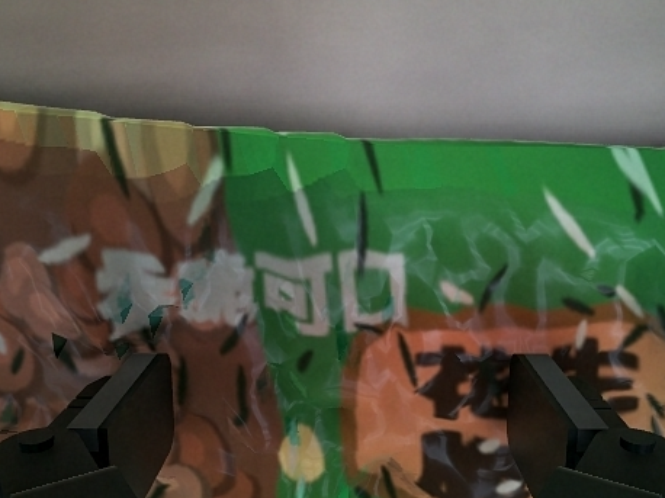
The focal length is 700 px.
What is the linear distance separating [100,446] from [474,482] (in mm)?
86

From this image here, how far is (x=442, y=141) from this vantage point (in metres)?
0.159

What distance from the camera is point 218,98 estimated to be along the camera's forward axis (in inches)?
6.40

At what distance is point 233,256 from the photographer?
145 millimetres

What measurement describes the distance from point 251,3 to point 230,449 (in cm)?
10.0

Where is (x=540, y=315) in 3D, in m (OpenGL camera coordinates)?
(0.045, -0.014, -0.148)

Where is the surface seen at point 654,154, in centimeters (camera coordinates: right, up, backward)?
(7.1, 2.1, -15.3)

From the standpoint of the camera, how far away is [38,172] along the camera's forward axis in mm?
146

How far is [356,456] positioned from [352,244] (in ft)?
0.162

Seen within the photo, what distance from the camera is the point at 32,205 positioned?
146 millimetres

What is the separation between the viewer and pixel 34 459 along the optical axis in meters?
0.099

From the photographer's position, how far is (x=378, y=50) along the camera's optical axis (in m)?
0.160

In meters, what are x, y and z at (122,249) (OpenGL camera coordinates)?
(-0.043, 0.000, -0.144)

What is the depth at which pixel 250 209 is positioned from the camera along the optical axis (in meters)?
0.146

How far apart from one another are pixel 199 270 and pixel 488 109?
76mm

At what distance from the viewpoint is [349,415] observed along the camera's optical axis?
154 millimetres

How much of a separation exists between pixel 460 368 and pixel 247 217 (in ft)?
0.184

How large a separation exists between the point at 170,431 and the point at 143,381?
0.024 meters
